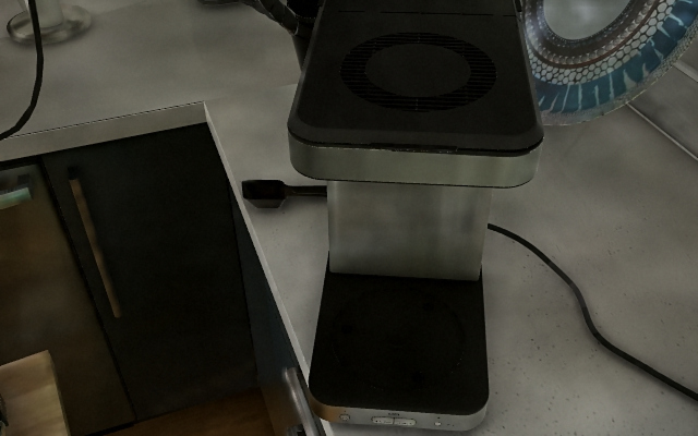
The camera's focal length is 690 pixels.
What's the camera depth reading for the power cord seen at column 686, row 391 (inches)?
27.1
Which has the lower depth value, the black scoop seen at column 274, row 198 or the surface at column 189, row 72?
black scoop seen at column 274, row 198
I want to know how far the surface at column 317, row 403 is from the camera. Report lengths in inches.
25.8
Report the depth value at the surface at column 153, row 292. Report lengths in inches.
53.7
